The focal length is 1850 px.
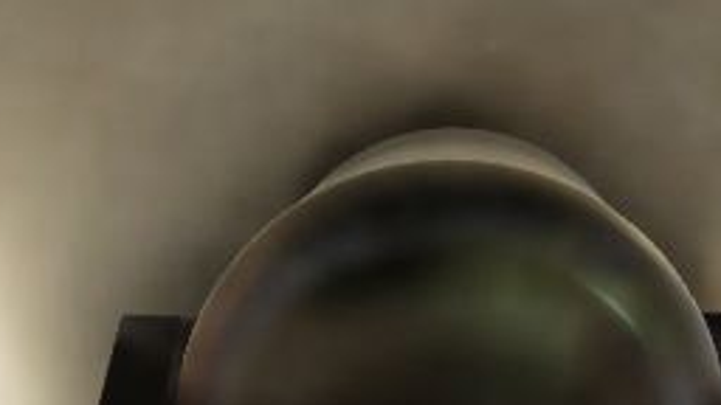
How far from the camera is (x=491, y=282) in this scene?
130 mm

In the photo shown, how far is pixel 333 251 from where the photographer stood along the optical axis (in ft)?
0.43

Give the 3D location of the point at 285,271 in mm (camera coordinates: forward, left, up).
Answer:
(133, 5, -5)

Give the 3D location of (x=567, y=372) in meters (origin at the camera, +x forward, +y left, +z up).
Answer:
(0.130, -0.015, -0.012)

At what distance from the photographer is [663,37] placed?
0.528ft

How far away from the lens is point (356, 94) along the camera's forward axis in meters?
0.16

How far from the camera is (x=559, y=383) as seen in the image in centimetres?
13.0

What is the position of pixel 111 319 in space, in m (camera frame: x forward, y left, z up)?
(0.171, 0.023, -0.011)

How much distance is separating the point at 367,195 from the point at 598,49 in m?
0.04

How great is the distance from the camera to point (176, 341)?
0.15 meters

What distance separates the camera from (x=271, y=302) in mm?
133

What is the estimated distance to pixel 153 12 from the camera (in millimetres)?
164

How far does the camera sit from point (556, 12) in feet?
0.53
